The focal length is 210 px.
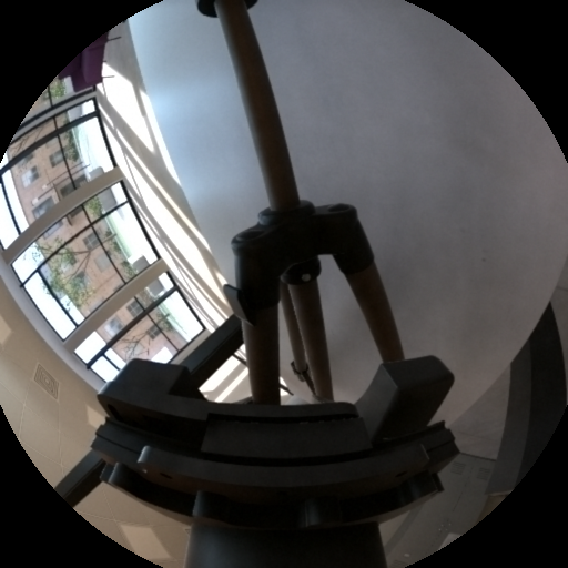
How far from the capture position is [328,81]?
0.285 ft

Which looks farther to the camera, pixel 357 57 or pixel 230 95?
pixel 230 95

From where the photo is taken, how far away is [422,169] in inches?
3.64

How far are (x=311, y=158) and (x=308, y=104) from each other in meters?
0.04

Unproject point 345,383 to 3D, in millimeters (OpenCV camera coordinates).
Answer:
(105, 170, 326)

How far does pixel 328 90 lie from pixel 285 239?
105 millimetres

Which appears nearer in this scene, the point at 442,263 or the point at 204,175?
the point at 442,263

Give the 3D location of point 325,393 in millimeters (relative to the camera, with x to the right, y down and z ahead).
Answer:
(40, 105, 183)

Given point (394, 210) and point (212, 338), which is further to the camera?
point (212, 338)

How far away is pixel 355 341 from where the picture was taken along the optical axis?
0.24 metres

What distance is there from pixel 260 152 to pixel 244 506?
4.59 inches

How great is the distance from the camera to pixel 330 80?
0.282ft

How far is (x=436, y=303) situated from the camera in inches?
5.40

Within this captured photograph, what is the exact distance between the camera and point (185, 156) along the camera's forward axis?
0.22 meters

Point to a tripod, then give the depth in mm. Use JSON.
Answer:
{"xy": [307, 234], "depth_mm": 93}

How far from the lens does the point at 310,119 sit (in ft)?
0.37

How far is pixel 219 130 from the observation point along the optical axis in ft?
0.54

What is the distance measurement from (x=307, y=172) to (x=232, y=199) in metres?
0.11
